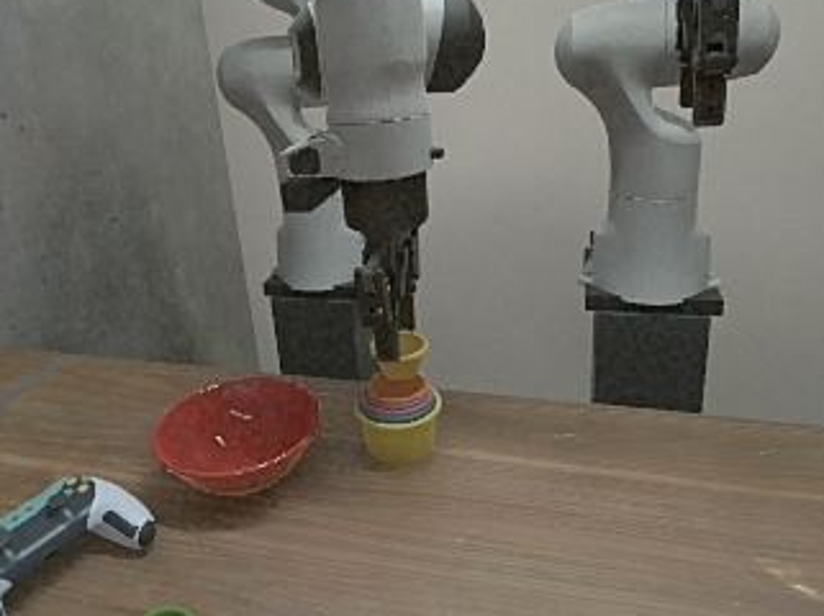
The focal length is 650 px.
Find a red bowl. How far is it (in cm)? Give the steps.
Location: (214, 429)
Edges: (152, 436), (312, 436)
Apparent size = 312 − 152 = 160 px
Actual size ≈ 15.8 cm
Depth = focal length × actual size ÷ apparent size = 650 × 15.8 ÷ 160 = 64.2 cm
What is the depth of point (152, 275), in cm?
146.5
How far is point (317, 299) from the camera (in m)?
1.04
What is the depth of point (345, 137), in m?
0.52
